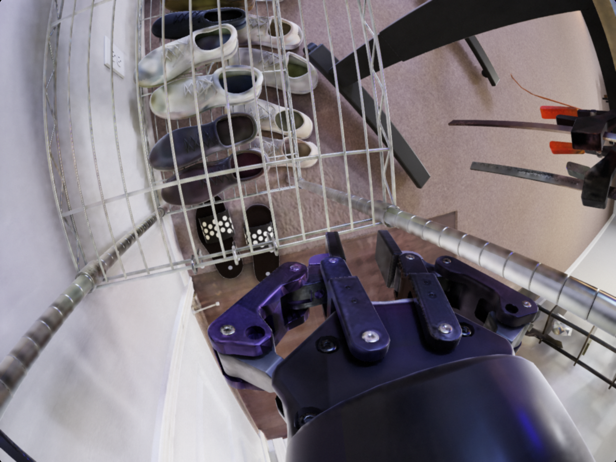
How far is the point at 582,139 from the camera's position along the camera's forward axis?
17.1 cm

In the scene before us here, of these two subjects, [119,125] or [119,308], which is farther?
[119,125]

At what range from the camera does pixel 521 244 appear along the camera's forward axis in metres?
1.422

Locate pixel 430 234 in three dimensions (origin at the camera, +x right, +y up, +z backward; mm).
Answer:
(119, -4, -238)

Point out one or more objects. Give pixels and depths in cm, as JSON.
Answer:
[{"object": "shoe rack", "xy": [549, 286], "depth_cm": 11.8}]

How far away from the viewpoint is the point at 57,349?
0.168 m

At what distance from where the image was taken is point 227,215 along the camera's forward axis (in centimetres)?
79.7

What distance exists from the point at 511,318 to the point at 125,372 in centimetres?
44.5

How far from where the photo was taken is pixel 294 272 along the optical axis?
118 mm

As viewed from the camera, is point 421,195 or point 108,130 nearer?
point 108,130

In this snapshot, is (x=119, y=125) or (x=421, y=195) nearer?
(x=119, y=125)

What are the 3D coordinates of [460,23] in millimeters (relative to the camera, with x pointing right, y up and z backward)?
(248, 338, -285)

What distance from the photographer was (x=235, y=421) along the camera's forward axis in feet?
2.644

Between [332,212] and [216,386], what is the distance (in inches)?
29.44

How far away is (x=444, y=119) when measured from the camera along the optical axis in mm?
981

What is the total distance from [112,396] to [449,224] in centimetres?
132.5

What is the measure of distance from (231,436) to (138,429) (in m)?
0.599

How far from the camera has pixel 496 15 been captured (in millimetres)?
221
